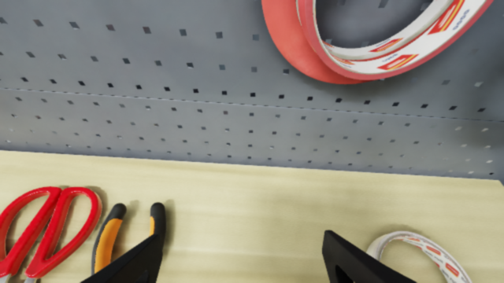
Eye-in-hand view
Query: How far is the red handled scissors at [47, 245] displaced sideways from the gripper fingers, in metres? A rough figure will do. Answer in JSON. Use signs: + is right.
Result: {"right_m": -0.18}
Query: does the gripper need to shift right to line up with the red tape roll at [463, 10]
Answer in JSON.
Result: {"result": true}
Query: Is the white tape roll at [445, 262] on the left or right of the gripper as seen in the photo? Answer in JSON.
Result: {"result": "right"}
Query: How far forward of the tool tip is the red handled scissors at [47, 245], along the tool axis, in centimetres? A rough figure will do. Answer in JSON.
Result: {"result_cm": 7}
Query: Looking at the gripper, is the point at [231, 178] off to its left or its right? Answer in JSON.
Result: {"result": "left"}
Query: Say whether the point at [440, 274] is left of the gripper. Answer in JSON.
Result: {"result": false}
